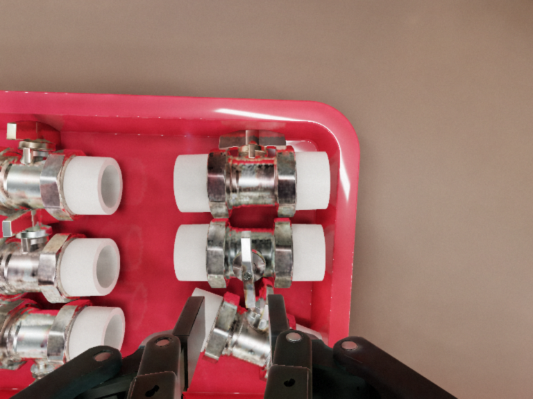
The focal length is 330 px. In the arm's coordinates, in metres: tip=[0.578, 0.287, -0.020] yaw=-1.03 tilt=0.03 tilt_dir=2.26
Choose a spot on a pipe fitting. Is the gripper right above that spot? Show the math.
Pipe fitting: at (277, 259)
Spot straight below the gripper: (244, 284)
Gap right in the image ~ 0.021 m
Gap up in the image ~ 0.010 m
Image right, in the arm's axes = (cos(yaw), sin(yaw)) = (cos(-1.03), sin(-1.03)) = (0.515, -0.857)
Image up, in the arm's axes = (-sin(yaw), cos(yaw)) = (0.857, 0.515)
Move = gap right * image right + gap up * image up = 0.021 * (0.515, -0.857) + 0.010 * (0.857, 0.515) = (0.019, -0.013) m
New position = tip + move = (0.578, 0.287) + (0.019, -0.013) = (0.597, 0.274) m
Length of the move = sqrt(0.019**2 + (-0.013)**2) = 0.023 m
Lined up (within 0.02 m)? 0.023 >= 0.02, so no
